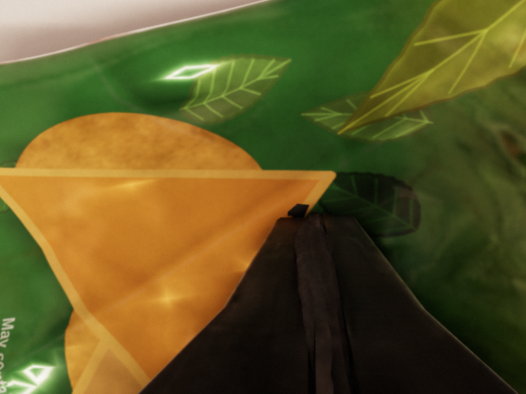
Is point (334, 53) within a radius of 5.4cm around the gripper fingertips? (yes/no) Yes.
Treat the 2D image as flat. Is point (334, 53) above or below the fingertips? Point (334, 53) appears above the fingertips in the 2D image.
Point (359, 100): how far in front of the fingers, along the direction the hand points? 0.5cm ahead.
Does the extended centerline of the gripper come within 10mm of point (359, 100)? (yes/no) No.
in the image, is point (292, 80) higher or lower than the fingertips In the image, point (292, 80) appears higher than the fingertips.
